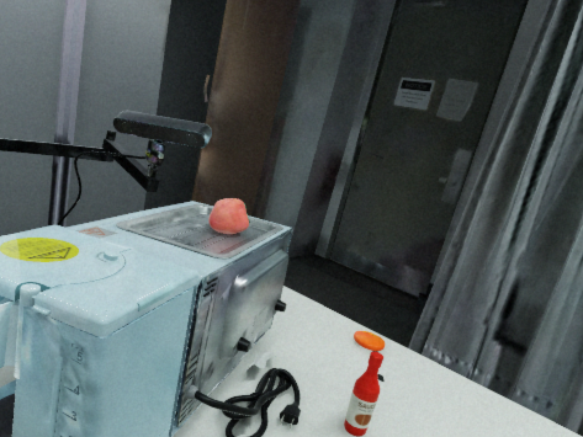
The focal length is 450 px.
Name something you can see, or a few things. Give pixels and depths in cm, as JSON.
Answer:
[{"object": "toy sauce bottle", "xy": [359, 414], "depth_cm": 56.5}, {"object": "black power cord", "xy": [260, 400], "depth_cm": 55.3}]

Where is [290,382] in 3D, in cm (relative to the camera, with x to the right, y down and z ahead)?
(-0.4, 23.1, 63.6)

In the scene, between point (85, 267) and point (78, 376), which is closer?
point (78, 376)

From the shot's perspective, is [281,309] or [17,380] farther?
[281,309]

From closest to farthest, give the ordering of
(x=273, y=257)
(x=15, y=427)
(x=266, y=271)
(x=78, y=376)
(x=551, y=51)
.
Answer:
(x=78, y=376) → (x=15, y=427) → (x=266, y=271) → (x=273, y=257) → (x=551, y=51)

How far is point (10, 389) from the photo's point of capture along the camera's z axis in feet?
1.435

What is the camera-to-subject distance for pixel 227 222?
601 mm

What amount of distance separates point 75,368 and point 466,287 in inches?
73.66

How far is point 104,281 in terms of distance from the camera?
34.8cm

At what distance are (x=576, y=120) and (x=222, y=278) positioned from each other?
5.365ft

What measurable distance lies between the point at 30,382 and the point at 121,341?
0.079 meters

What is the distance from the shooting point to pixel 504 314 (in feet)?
6.006

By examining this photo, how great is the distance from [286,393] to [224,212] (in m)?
0.267

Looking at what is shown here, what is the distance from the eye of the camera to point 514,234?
5.927ft

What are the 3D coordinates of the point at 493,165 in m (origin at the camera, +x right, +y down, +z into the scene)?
(0.790, -0.208, 1.877)

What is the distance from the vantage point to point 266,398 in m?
0.571

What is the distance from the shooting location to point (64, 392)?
0.308m

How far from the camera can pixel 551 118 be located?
1730 mm
